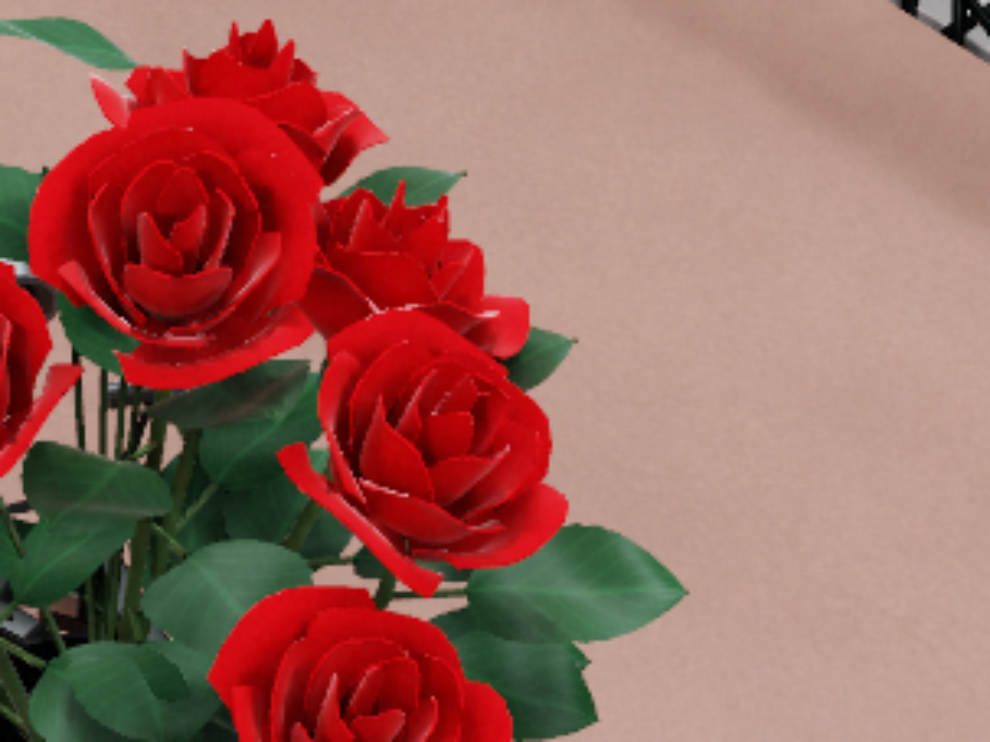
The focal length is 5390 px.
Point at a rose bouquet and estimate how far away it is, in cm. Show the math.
Position in the image: (200, 230)
Edges: (23, 732), (447, 201)
Size in pixels = √((447 - 23)² + (732 - 201)²) = 680 px
Actual size ≈ 16.8 cm
Depth = focal length · actual size / size in pixels = 5390 · 16.8 / 680 = 133.2 cm
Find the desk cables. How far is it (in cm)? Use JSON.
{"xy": [962, 14], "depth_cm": 207.9}
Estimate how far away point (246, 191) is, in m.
1.251
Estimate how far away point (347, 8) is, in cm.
208.0
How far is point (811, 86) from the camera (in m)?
2.046
